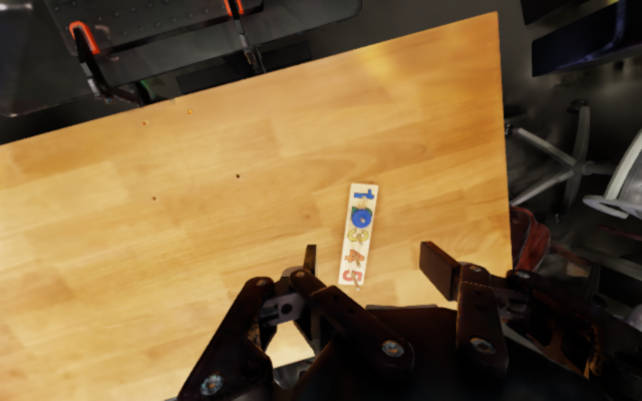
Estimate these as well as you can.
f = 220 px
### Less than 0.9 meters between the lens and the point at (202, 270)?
yes

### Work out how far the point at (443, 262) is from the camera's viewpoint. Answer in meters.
0.13 meters

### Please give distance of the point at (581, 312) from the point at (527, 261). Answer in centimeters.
165 centimeters

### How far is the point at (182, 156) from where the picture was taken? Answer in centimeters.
39 centimeters

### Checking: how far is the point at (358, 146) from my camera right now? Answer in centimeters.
41 centimeters

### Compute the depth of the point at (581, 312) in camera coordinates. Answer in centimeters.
8 centimeters

